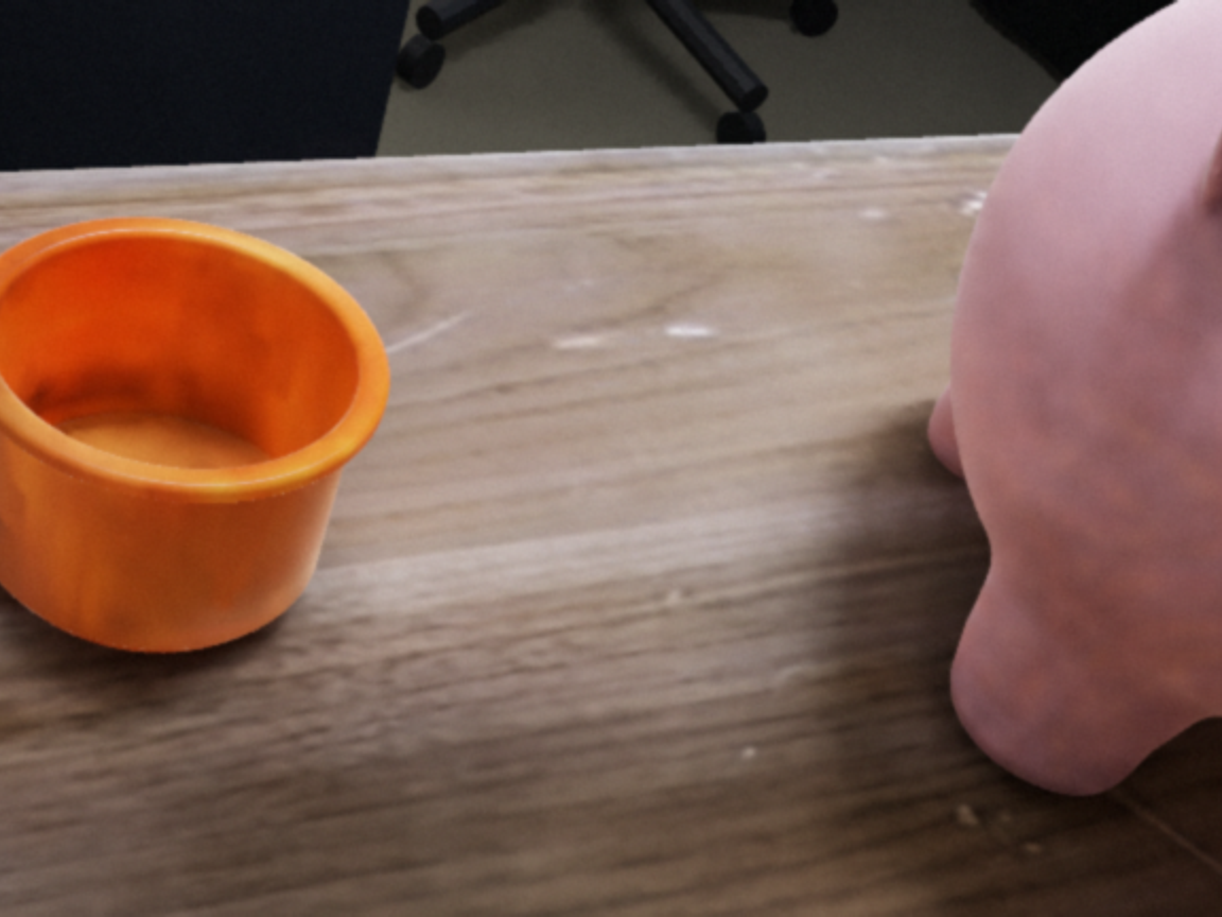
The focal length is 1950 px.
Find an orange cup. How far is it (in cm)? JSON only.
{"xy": [228, 391], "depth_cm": 30.6}
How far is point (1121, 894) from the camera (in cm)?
28.6
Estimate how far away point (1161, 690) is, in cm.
27.6
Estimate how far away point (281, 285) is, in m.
0.291
